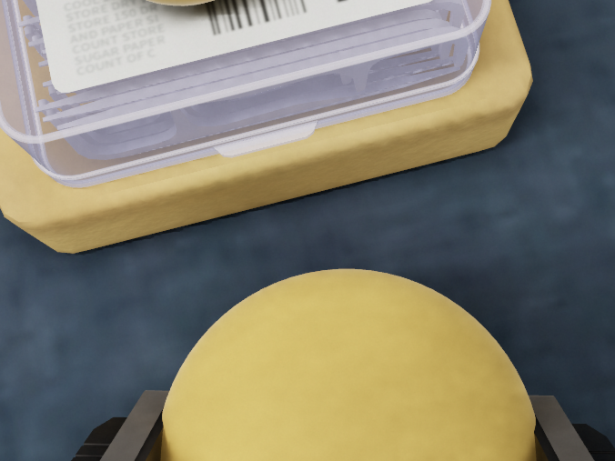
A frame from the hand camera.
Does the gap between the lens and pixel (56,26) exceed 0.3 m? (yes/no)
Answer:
No
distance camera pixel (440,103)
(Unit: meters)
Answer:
0.167
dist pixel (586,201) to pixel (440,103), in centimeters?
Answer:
4.7
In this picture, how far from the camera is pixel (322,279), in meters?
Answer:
0.136
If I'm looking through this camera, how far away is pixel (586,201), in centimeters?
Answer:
19.0
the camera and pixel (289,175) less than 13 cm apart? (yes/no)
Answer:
No
